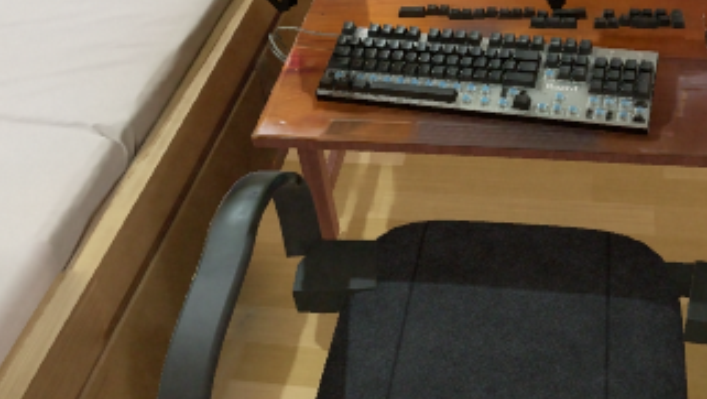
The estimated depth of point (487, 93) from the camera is 116.4 cm.
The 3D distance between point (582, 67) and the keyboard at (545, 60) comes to 5.7 cm.
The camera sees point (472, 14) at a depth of 134.0 cm.
